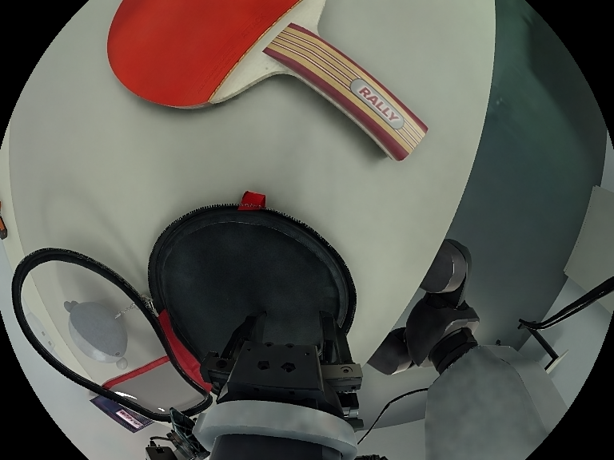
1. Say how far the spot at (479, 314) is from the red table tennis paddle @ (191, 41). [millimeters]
2082 mm.
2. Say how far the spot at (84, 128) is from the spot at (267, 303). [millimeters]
231 mm.
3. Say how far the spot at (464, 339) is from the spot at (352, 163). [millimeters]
341 mm.
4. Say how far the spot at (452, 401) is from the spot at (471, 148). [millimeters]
301 mm.
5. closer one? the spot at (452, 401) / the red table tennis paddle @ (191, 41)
The red table tennis paddle @ (191, 41).
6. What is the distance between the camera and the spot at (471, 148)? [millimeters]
129 mm.
